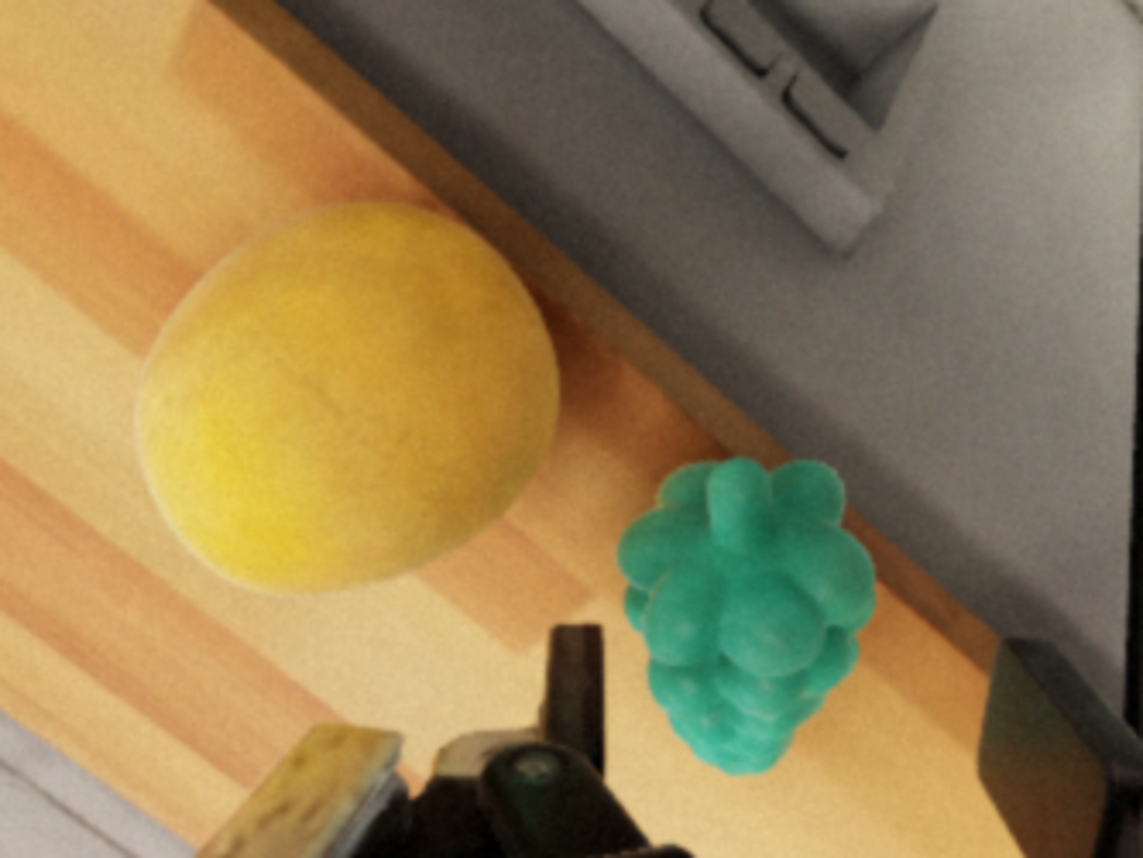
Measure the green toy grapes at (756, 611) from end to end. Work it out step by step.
Physical size ≈ 4.8 cm
Edges: (708, 460), (795, 734)
Apparent size = √((795 − 708)² + (734 − 460)²) = 287 px
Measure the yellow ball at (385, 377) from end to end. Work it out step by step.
Physical size ≈ 6.1 cm
Edges: (153, 493), (534, 303)
Apparent size = √((534 − 153)² + (493 − 303)²) = 426 px
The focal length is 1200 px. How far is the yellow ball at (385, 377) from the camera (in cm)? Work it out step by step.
Distance = focal length × physical size / apparent size = 1200 × 6.1 / 426 = 17.2 cm
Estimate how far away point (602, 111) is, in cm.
26.0
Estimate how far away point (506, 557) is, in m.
0.24
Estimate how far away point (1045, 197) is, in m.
0.40
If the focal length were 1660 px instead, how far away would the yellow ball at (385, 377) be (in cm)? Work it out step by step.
Distance = focal length × physical size / apparent size = 1660 × 6.1 / 426 = 23.8 cm
